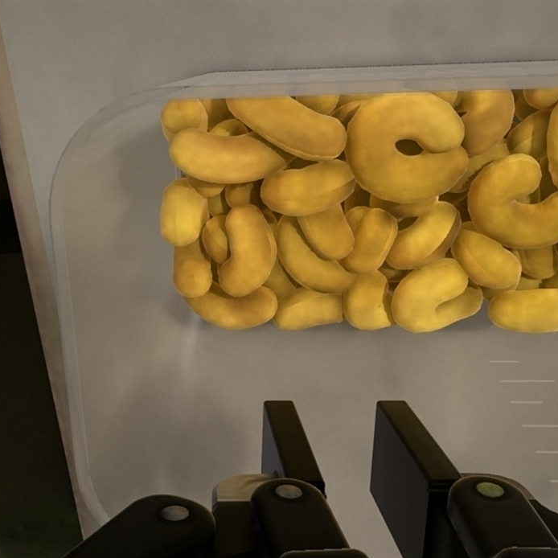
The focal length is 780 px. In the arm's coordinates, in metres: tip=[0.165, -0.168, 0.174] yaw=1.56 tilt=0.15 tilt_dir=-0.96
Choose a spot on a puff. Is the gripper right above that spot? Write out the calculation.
Puff: at (254, 227)
Spot straight below the gripper: (316, 289)
Error right in the picture ~ -0.021 m
Error up in the picture ~ 0.023 m
Picture right, in the arm's axes = (cos(yaw), sin(yaw)) = (cos(1.56), sin(1.56)) = (0.011, 1.000)
Picture up, in the arm's axes = (-sin(yaw), cos(yaw)) = (-1.000, 0.011)
Move = error right * picture right + error up * picture up = -0.021 * (0.011, 1.000) + 0.023 * (-1.000, 0.011) = (-0.023, -0.021) m
Target = tip + move = (0.165, -0.168) + (-0.023, -0.021) = (0.142, -0.189) m
Distance to move = sqrt((-0.023)**2 + (-0.021)**2) = 0.031 m
Lined up (within 0.02 m)? 0.031 >= 0.02, so no
